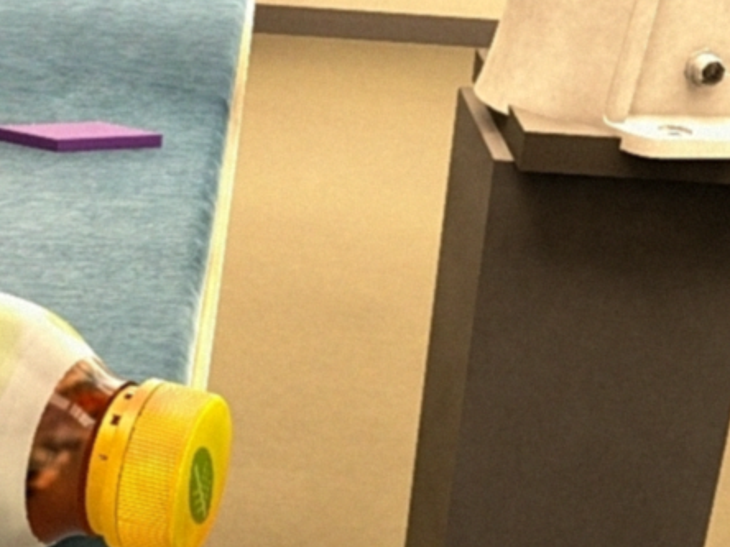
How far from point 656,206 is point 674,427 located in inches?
4.90

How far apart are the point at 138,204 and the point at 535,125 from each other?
20.4 centimetres

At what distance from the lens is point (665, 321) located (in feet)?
2.304

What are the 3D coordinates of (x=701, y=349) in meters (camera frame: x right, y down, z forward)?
(0.170, 0.038, 0.709)

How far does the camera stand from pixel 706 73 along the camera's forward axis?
0.646 meters

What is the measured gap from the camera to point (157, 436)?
28.9cm

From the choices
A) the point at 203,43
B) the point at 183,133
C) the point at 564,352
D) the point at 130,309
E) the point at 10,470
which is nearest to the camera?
the point at 10,470

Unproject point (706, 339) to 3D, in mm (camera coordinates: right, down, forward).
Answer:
(172, 33, 708)

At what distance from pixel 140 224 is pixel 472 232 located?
23.0cm

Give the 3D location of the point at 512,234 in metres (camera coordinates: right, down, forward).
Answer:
(0.072, -0.020, 0.679)

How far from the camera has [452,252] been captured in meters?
0.777

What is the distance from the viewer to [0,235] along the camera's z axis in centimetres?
51.0

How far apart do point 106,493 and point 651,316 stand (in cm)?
45.9

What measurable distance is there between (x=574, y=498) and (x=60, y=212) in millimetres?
339

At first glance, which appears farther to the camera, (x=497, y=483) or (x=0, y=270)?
(x=497, y=483)

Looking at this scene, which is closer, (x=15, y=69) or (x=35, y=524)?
(x=35, y=524)

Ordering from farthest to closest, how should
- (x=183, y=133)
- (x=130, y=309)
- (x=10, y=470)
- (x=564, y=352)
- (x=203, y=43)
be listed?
(x=203, y=43) > (x=564, y=352) > (x=183, y=133) > (x=130, y=309) > (x=10, y=470)

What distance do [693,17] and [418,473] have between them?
349mm

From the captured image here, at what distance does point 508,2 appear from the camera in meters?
0.702

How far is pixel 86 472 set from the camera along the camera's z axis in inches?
11.56

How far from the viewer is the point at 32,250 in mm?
500

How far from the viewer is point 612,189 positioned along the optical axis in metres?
0.674

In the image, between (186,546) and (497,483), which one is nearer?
(186,546)
